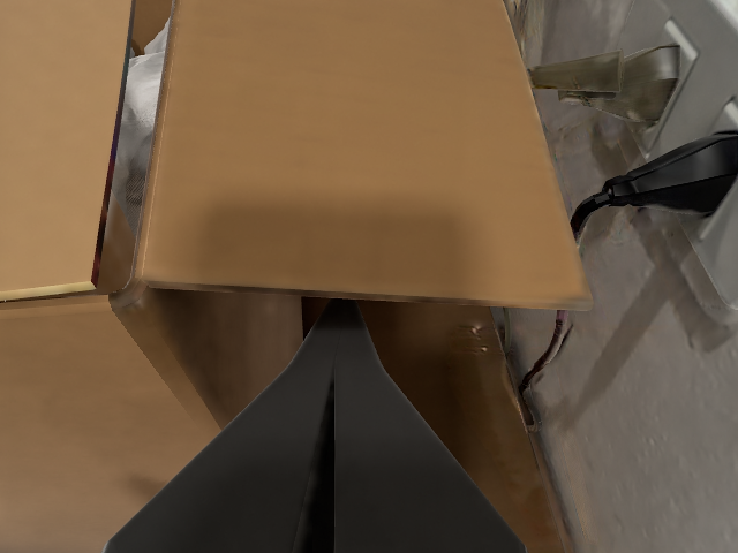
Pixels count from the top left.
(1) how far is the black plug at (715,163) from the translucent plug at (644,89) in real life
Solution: around 4.4 cm
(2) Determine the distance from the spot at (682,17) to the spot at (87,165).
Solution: around 19.6 cm
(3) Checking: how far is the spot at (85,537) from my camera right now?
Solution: around 19.4 cm
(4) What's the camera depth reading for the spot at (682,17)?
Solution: around 19.9 cm
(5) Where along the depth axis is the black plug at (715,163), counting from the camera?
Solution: around 17.8 cm
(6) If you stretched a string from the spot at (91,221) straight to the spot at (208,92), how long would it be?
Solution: around 4.0 cm
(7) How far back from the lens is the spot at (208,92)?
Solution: around 11.0 cm
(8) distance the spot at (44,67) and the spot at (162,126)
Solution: around 2.2 cm
